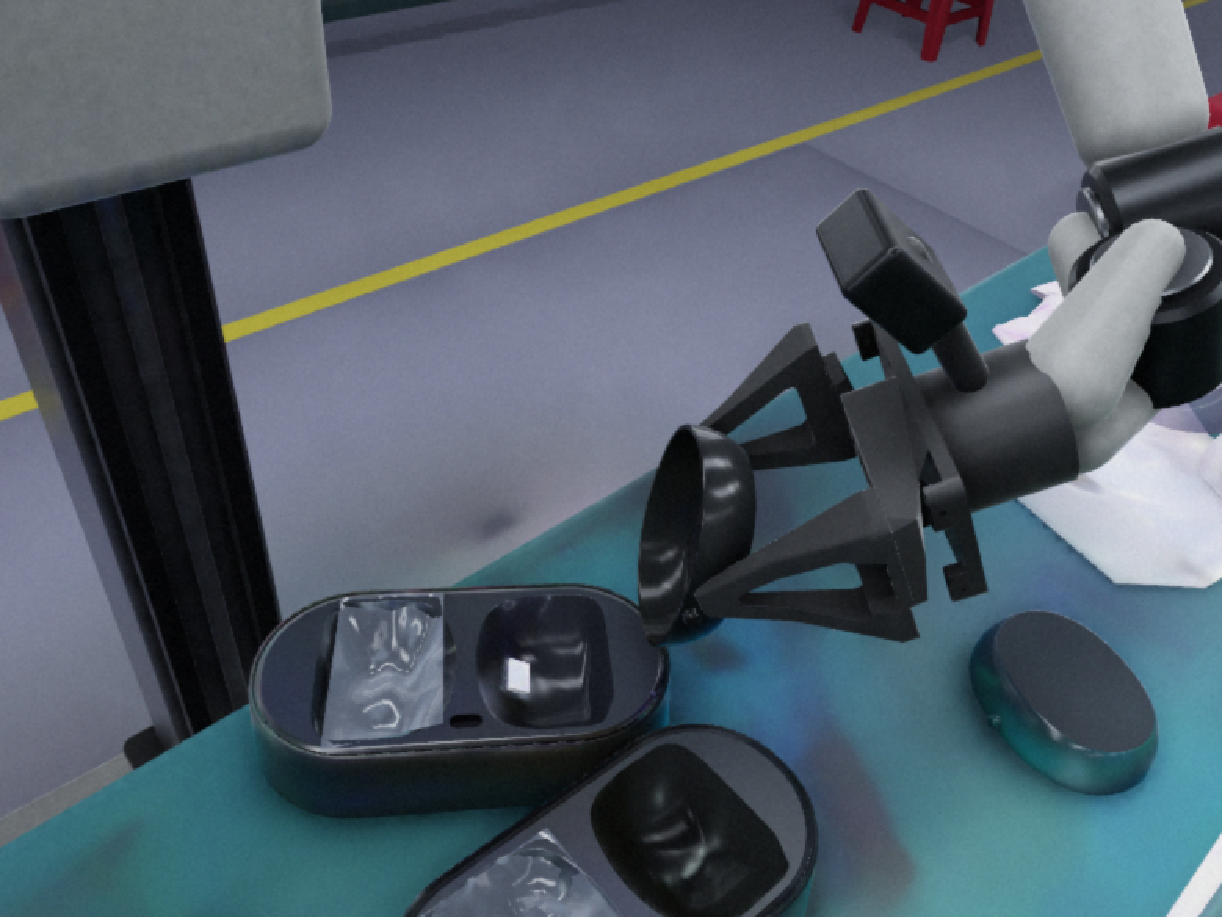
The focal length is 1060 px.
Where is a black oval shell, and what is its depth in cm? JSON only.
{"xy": [685, 524], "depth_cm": 46.2}
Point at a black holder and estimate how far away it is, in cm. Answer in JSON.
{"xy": [652, 914], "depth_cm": 37.3}
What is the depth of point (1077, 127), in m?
0.454
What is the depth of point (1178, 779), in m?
0.487
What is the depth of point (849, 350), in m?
2.080
